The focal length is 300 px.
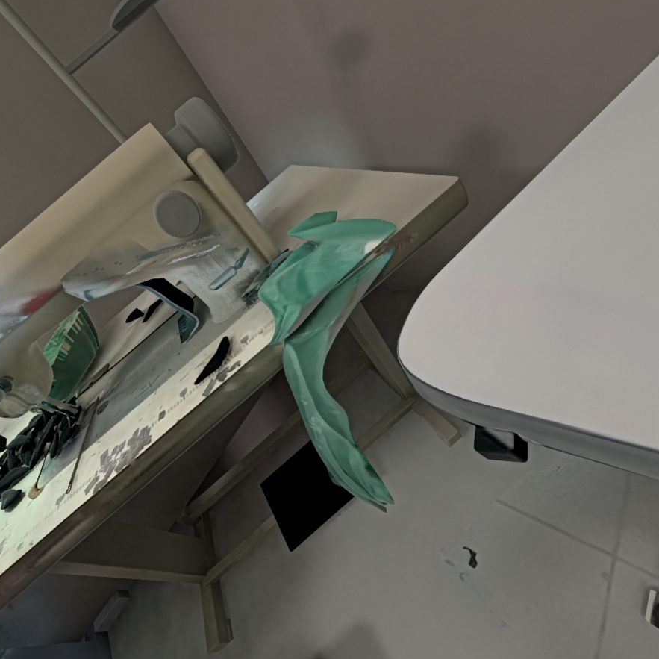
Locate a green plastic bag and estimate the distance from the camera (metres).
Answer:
(315, 316), 0.337 metres

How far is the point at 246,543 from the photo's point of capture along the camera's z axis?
35.47 inches

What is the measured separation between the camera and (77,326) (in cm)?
56.0

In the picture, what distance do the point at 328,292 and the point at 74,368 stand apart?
0.542 m

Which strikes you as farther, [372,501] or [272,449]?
[272,449]

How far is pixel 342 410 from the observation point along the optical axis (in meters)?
0.317

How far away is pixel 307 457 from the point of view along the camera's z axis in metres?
0.951

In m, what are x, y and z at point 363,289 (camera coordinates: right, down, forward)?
(0.039, -0.046, 0.340)

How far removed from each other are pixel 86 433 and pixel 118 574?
59.0 centimetres

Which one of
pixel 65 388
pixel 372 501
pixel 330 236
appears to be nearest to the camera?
pixel 372 501

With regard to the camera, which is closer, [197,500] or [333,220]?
[333,220]

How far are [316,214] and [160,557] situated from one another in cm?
102.2

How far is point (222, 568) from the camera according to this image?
887 millimetres

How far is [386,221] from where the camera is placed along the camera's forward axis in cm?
36.2

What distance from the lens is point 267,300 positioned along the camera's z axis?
34.3 cm

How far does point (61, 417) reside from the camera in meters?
0.487

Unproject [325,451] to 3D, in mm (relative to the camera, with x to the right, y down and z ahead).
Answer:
(-5, 134, 323)

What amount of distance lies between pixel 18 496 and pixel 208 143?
1.777ft
